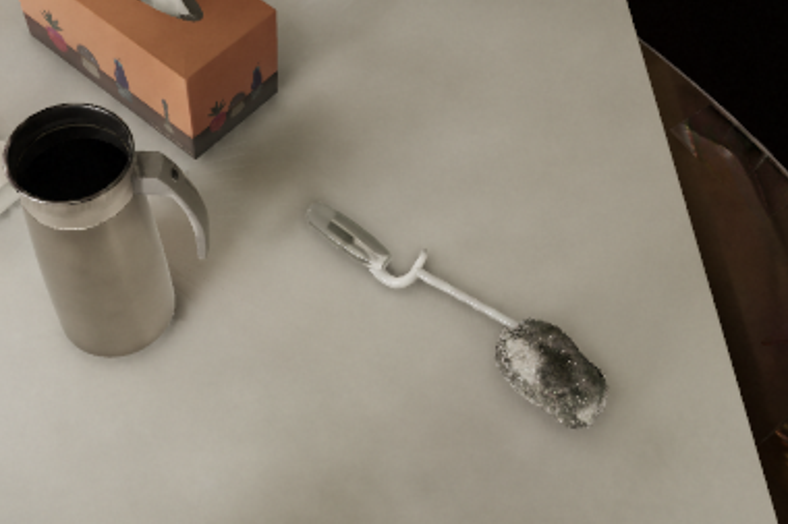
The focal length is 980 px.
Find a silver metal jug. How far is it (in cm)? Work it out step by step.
Pixel: (121, 268)
Edge pixels: (34, 250), (198, 191)
Size in pixels = √((198 - 34)² + (250 - 191)²) = 174 px
True size ≈ 12.2 cm
Distance = focal length · true size / size in pixels = 980 · 12.2 / 174 = 68.7 cm
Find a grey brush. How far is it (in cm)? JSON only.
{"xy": [542, 371], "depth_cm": 80.5}
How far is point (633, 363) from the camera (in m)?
0.870
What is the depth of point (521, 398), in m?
0.838
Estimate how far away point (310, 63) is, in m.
1.025
